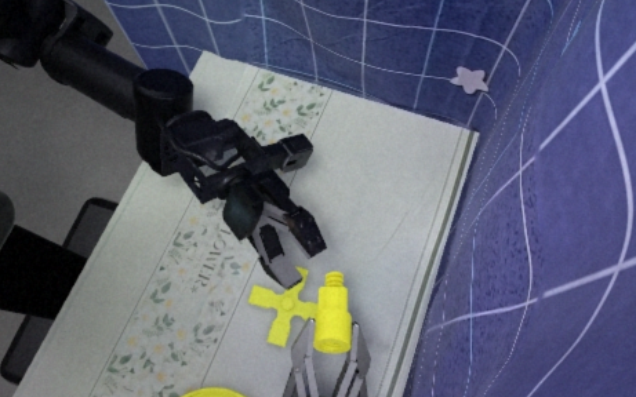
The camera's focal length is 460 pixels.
- Which is at a greater distance from the camera, pixel (x=148, y=40) or the yellow threaded column near (x=337, y=326)?
1. pixel (x=148, y=40)
2. the yellow threaded column near (x=337, y=326)
- 1. pixel (x=148, y=40)
- How much farther into the scene does pixel (x=75, y=131) lie than pixel (x=60, y=298)?
1. 77 centimetres
2. 27 centimetres
3. 46 centimetres
4. 130 centimetres
- 1. 77 centimetres
- What's the camera's distance to pixel (x=453, y=113)?
1. 87 centimetres
2. 53 centimetres
3. 32 centimetres
4. 143 centimetres
- 1. 87 centimetres
- Tell me which of pixel (x=18, y=301) and pixel (x=629, y=93) is more distant from the lens.
1. pixel (x=18, y=301)
2. pixel (x=629, y=93)
- 1. pixel (x=18, y=301)
- Based on this photo, what's the distance between the yellow threaded column near (x=337, y=326) and pixel (x=148, y=40)?
1. 76 centimetres
2. 137 centimetres
- 1. 76 centimetres
- Depth estimate for pixel (x=323, y=48), please.
1. 46 centimetres
2. 83 centimetres
3. 14 centimetres
4. 26 centimetres
- 2. 83 centimetres
- How far is pixel (x=60, y=298) from pixel (x=323, y=48)?
1. 76 centimetres
2. 41 centimetres
3. 22 centimetres
4. 142 centimetres
- 1. 76 centimetres
